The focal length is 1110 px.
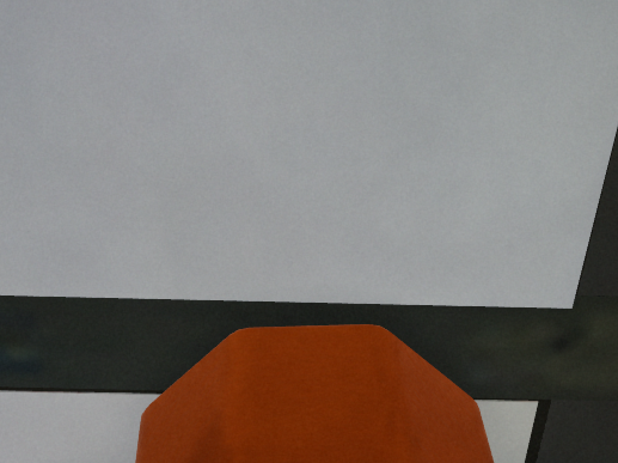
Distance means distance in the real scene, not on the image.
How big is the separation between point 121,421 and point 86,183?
0.034m

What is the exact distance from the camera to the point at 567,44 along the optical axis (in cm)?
11.2

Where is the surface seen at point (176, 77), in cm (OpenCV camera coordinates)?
(-1.4, -1.6, 11.2)

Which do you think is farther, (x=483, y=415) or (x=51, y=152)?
(x=483, y=415)

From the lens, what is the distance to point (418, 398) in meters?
0.087

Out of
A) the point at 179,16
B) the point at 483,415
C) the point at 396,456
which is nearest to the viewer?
the point at 396,456

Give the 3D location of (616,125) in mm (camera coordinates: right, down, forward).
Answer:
(32, -11, 117)

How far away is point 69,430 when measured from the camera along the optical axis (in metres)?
0.137

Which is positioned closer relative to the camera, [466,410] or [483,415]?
[466,410]

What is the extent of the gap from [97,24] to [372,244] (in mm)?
39

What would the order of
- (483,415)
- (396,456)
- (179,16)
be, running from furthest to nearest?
(483,415) → (179,16) → (396,456)

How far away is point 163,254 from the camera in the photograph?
0.405 ft

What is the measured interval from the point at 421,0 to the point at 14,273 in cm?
5.4

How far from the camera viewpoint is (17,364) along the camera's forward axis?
131 millimetres

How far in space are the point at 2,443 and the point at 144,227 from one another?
37 millimetres

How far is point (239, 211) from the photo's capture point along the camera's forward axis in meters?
0.121

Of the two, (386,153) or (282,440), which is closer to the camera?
(282,440)

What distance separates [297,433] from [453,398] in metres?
0.018

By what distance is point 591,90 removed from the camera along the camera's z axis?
0.378ft

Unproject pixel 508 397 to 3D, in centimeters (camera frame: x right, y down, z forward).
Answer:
(2.4, 2.0, 13.7)

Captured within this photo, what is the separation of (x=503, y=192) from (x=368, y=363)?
40mm

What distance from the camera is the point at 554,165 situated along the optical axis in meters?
0.120

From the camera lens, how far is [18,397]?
0.133 m
